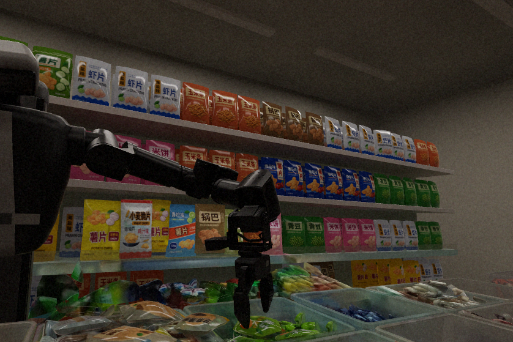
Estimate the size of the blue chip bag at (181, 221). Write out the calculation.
Physical size ≈ 22.9 cm
Endpoints: (180, 248), (182, 204)
Size in pixels = √((182 − 180)² + (248 − 204)²) = 44 px
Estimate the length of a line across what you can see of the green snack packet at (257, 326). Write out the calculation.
Physical size ≈ 10.9 cm
Endpoints: (234, 326), (280, 326)
Size in pixels = 280 − 234 = 46 px
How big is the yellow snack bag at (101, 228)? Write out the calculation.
Physical size ≈ 22.9 cm
Endpoints: (100, 250), (103, 200)
Size in pixels = √((103 − 100)² + (250 − 200)²) = 50 px
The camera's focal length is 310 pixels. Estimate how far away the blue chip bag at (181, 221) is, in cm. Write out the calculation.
Distance = focal length × physical size / size in pixels = 310 × 22.9 / 44 = 161.3 cm
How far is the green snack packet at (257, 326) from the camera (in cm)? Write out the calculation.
Distance = focal length × physical size / size in pixels = 310 × 10.9 / 46 = 73.5 cm
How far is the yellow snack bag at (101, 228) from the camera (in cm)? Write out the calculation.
Distance = focal length × physical size / size in pixels = 310 × 22.9 / 50 = 142.0 cm
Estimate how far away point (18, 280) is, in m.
0.873
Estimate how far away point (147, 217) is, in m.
1.493
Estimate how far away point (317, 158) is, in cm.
232.3
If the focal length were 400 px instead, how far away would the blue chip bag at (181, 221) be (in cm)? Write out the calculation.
Distance = focal length × physical size / size in pixels = 400 × 22.9 / 44 = 208.2 cm
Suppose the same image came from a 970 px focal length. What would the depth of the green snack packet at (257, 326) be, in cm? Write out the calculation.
Distance = focal length × physical size / size in pixels = 970 × 10.9 / 46 = 229.8 cm
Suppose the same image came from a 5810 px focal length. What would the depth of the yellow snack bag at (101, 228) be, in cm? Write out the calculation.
Distance = focal length × physical size / size in pixels = 5810 × 22.9 / 50 = 2661.0 cm
